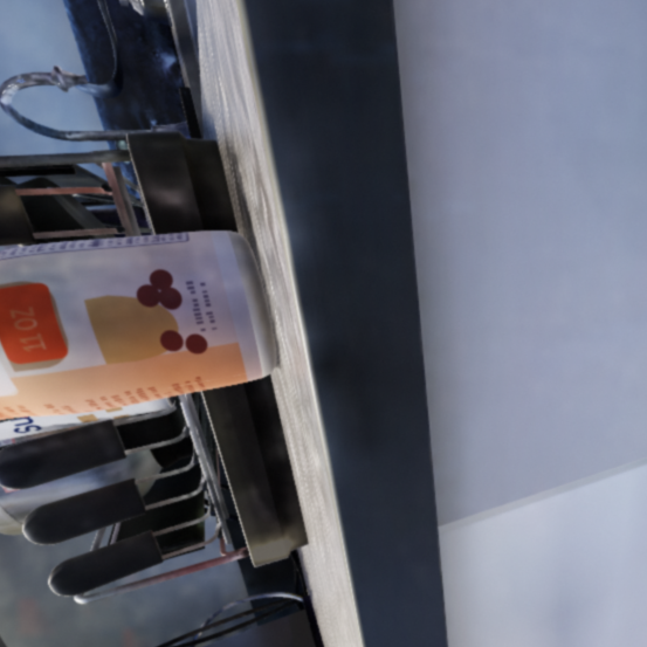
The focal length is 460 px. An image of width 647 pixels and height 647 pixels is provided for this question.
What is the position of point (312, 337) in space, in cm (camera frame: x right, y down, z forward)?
(-0.1, 0.6, 14.0)

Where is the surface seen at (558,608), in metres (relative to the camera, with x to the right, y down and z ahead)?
(0.122, 0.150, 0.193)

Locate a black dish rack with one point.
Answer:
(239,431)

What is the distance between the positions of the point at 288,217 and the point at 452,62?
0.227 feet

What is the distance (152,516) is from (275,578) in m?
0.480

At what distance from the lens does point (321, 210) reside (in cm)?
13.6

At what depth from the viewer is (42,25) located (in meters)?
0.687

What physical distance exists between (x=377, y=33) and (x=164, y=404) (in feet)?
0.934

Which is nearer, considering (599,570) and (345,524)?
(345,524)

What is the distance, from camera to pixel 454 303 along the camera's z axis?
16.0cm

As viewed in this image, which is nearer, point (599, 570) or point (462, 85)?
point (462, 85)

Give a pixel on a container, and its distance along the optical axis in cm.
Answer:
[61,302], 20.4 cm

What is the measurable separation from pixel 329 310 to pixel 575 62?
4.51 inches

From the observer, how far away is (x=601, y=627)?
203 millimetres

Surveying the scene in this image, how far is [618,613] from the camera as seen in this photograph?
20.4 centimetres

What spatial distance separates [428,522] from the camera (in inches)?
6.18

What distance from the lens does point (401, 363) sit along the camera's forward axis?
0.480 ft

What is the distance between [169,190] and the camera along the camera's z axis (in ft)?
0.978
